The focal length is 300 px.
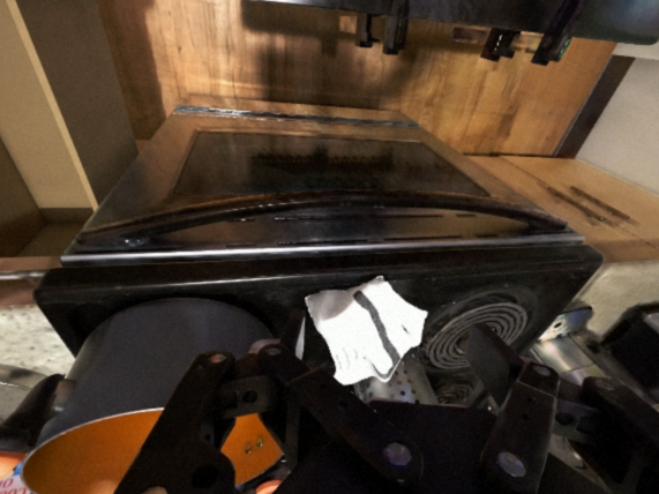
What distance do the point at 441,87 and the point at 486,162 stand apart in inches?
13.31

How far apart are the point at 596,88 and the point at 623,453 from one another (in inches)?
69.06

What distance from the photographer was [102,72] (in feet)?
1.79

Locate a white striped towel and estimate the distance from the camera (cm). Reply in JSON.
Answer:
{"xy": [361, 341], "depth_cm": 33.6}

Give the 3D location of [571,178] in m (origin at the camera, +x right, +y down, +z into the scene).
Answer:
(0.919, -0.259, 1.119)

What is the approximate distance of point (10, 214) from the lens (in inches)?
24.82

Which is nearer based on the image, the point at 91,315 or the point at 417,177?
the point at 91,315

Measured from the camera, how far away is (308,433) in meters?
0.09

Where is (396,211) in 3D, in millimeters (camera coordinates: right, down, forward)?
(113, -59, 502)

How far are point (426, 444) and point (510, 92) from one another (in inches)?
59.90

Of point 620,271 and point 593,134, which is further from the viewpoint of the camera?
point 593,134

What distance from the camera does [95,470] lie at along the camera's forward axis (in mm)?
330

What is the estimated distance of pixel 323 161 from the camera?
25.70 inches

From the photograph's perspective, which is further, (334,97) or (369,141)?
(334,97)

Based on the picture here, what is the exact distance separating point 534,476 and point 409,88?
128.4 cm

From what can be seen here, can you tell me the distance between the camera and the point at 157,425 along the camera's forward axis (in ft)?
0.25

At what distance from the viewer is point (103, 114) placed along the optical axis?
54.1 cm

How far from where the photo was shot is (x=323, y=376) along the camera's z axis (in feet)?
0.30
